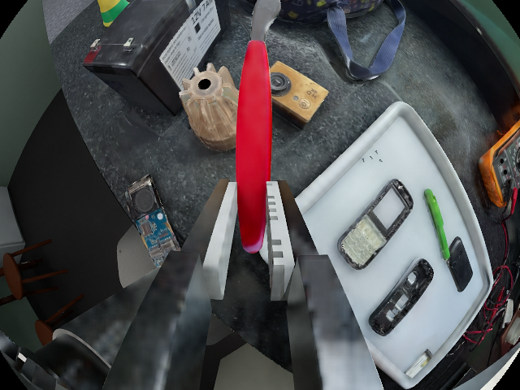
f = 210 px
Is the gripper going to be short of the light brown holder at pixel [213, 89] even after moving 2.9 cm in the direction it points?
Yes

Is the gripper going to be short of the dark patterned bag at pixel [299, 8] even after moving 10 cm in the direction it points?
Yes

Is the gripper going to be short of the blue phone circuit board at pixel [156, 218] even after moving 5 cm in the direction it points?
Yes

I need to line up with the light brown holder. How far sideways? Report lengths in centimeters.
2.7 cm left

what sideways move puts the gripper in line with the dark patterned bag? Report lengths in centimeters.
5.1 cm right

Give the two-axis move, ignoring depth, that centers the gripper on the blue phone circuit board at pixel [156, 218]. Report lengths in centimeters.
10.0 cm left / 6.9 cm down

